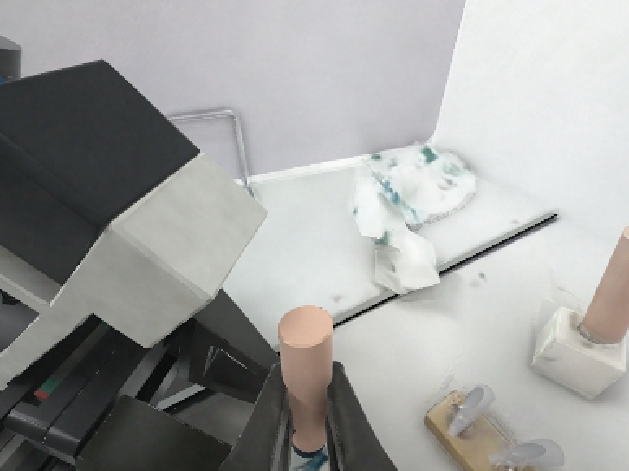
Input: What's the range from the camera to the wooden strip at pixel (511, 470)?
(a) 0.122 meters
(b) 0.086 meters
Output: a
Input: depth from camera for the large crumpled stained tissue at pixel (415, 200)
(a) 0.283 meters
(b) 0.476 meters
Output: a
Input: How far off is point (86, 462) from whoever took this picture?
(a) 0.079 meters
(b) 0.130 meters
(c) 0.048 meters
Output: a
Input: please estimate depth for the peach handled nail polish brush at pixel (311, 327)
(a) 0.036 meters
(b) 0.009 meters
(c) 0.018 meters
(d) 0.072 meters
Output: d
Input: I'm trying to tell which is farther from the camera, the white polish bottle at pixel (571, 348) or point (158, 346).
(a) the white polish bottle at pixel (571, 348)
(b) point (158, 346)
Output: a
